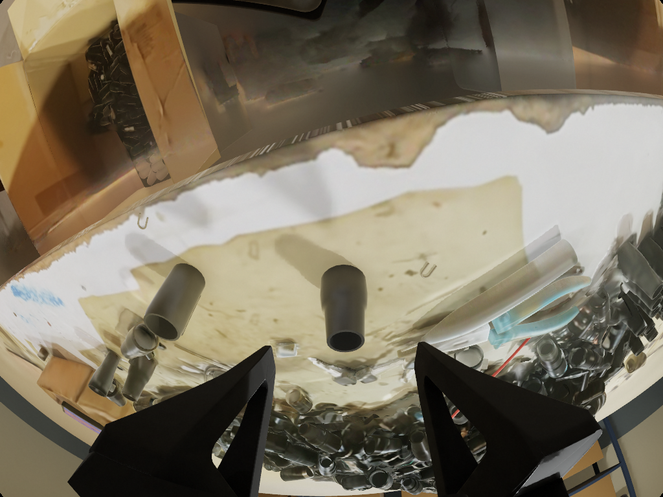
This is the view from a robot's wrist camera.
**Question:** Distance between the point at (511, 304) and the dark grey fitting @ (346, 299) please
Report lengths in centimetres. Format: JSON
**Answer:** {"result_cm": 10.6}

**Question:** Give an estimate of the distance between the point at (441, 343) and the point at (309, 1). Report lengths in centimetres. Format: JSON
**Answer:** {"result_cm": 72.4}

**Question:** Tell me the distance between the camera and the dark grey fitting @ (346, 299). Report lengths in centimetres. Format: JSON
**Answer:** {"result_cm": 13.6}

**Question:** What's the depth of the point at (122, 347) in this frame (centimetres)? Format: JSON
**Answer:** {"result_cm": 18.8}

